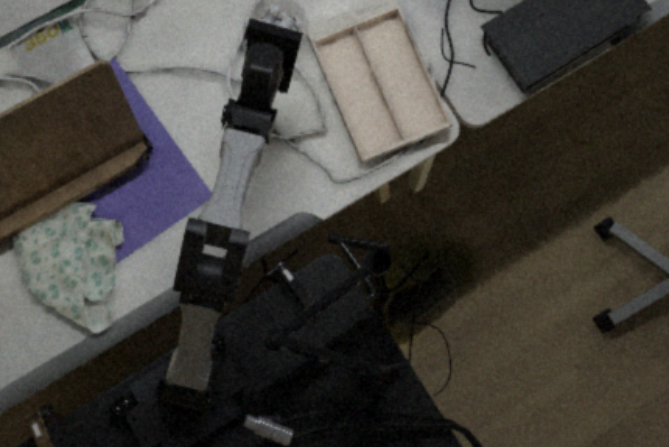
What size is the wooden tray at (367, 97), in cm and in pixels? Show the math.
Actual size ≈ 28.0 cm
Opposite edges: (350, 11), (407, 145)
Size in pixels = √((407 - 350)² + (145 - 11)²) = 146 px
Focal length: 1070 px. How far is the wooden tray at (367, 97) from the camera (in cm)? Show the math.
Depth = focal length · actual size / size in pixels = 1070 · 28.0 / 146 = 205.2 cm
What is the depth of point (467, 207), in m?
2.724
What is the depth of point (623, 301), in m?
2.677
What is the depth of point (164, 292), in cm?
191.5
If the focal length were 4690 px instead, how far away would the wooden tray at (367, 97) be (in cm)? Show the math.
Depth = focal length · actual size / size in pixels = 4690 · 28.0 / 146 = 899.5 cm
